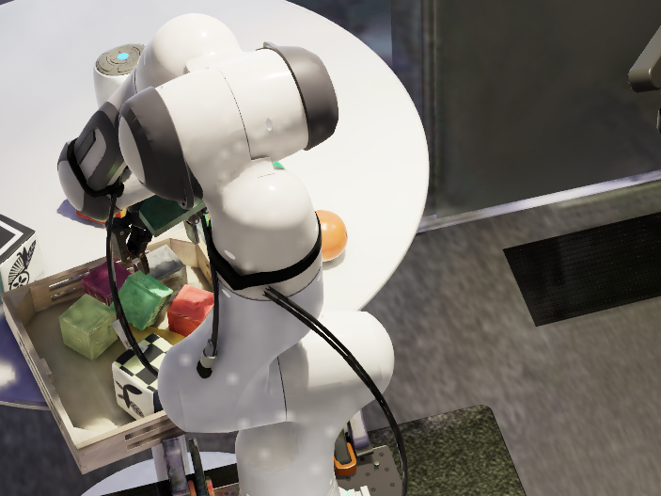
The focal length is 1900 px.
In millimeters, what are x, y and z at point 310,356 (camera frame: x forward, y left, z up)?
(2014, 21, -114)

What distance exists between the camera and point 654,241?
162.89 inches

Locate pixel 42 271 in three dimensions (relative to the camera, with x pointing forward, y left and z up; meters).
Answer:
(2.656, 0.400, -0.033)

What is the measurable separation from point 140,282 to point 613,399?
1.565 meters

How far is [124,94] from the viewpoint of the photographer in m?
2.025

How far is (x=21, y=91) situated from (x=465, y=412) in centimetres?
90.9

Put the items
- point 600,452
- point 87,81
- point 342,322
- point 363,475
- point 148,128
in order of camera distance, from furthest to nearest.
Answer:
1. point 600,452
2. point 87,81
3. point 363,475
4. point 342,322
5. point 148,128

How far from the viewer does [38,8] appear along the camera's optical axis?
3.081m

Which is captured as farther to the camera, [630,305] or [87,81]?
[630,305]

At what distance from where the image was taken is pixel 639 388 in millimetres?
3850

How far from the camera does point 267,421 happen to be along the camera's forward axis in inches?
80.16

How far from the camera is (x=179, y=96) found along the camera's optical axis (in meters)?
1.816

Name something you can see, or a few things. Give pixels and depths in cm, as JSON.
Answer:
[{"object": "light green cube", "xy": [91, 329], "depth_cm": 250.7}]

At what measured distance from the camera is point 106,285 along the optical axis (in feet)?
8.413

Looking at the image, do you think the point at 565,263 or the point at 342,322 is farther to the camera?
the point at 565,263

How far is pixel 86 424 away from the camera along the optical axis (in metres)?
2.464

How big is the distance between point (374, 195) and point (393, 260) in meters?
0.134

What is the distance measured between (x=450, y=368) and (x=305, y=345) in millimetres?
1917
